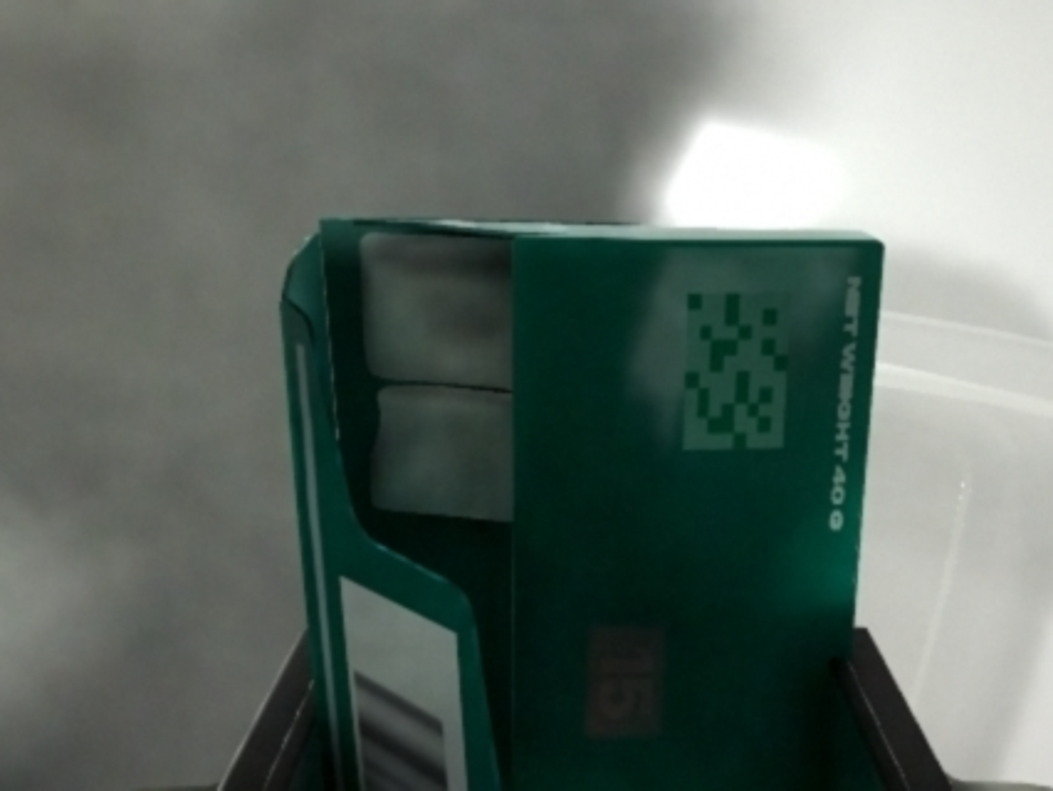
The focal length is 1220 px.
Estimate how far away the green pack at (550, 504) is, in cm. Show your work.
True size ≈ 5.3 cm
Edges: (297, 504), (862, 504)
Size in pixels = 862 - 297 = 565 px
Depth = focal length * true size / size in pixels = 1220 * 5.3 / 565 = 11.4 cm
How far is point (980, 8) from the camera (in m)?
0.216
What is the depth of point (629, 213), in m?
0.223
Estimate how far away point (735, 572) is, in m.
0.120
